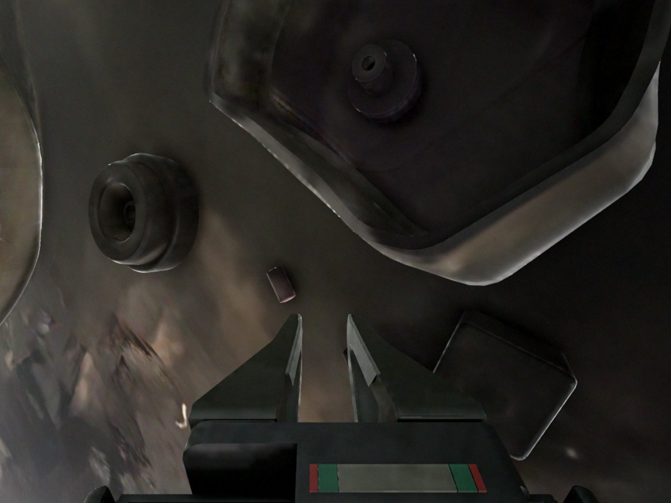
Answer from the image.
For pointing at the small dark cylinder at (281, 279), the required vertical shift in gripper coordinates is down.
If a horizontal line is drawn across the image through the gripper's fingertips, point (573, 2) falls above it.
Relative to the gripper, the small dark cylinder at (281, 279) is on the left.
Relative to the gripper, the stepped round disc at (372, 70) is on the right.
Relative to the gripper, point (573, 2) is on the right.
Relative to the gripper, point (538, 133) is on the right.
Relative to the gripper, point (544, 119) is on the right.
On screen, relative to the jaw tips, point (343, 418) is lower.
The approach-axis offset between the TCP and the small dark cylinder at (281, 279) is 10.5 cm.
